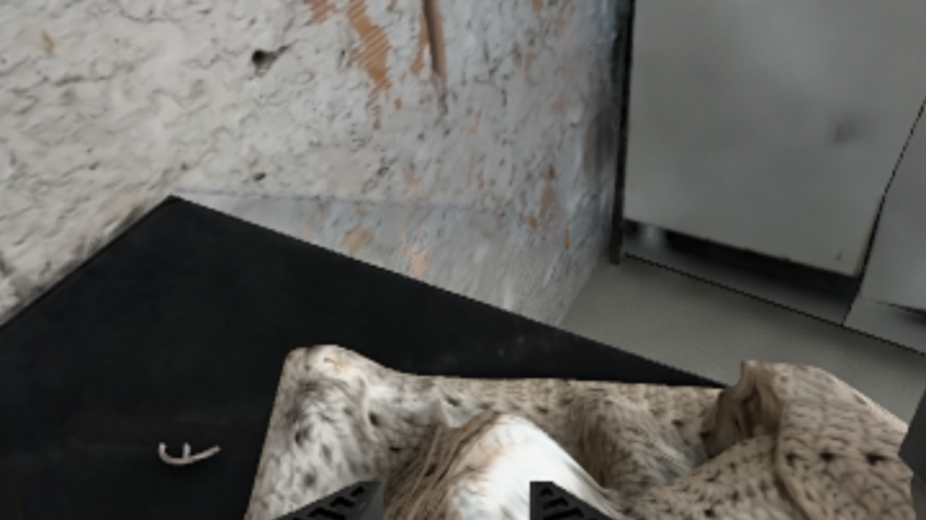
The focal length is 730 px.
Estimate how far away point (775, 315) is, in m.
1.347
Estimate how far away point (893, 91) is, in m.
0.945
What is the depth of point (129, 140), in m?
0.429
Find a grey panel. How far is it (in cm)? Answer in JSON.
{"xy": [811, 86], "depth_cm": 99.0}
